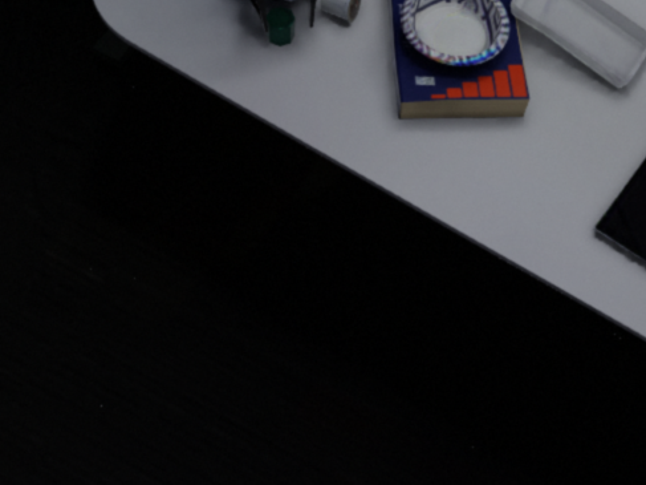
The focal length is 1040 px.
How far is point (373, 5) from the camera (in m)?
1.542
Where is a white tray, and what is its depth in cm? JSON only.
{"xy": [602, 36], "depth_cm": 156.1}
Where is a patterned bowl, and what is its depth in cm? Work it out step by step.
Position in the image: (441, 33)
Opposite edges: (400, 21), (509, 21)
Apparent size = 509 − 400 = 109 px
Actual size ≈ 15.3 cm
Depth = focal length × actual size ÷ apparent size = 1040 × 15.3 ÷ 109 = 146.0 cm
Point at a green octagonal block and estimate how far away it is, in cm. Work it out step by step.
Position in the image: (283, 16)
Opposite edges: (281, 6), (281, 46)
Apparent size = 46 − 6 = 40 px
Actual size ≈ 5.5 cm
Depth = focal length × actual size ÷ apparent size = 1040 × 5.5 ÷ 40 = 143.0 cm
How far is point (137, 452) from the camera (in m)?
1.890
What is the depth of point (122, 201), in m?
2.127
